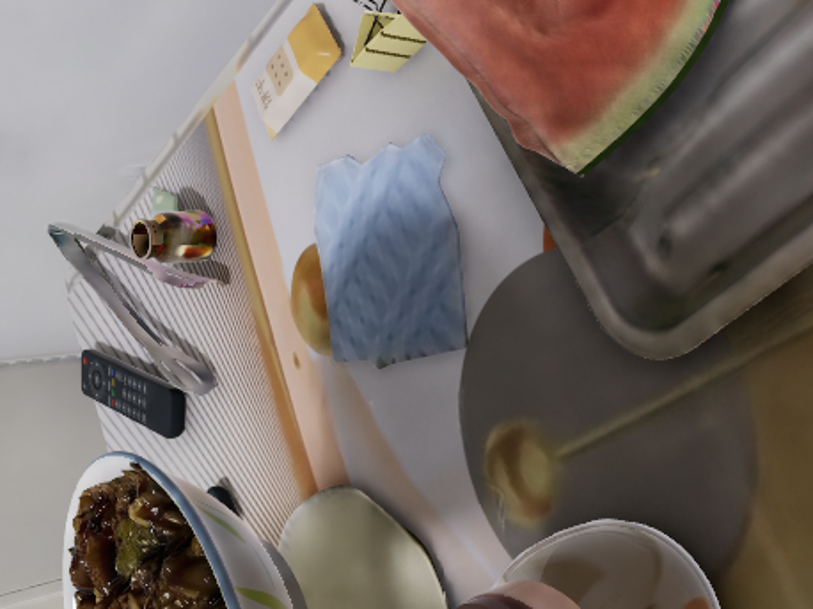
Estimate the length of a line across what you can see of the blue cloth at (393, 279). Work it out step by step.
Physical span ≈ 12.8 cm
Opposite edges: (375, 154), (405, 360)
Span in the image = √((405 − 375)² + (360 − 154)²) = 208 px
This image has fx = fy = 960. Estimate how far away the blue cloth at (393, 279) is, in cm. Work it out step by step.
Distance = focal length × physical span ÷ span in the image = 960 × 12.8 ÷ 208 = 59.1 cm
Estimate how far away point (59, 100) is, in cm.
86.8
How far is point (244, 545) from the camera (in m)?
0.373
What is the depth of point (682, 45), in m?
0.416
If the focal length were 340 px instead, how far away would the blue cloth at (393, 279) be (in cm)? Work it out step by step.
Distance = focal length × physical span ÷ span in the image = 340 × 12.8 ÷ 208 = 20.9 cm
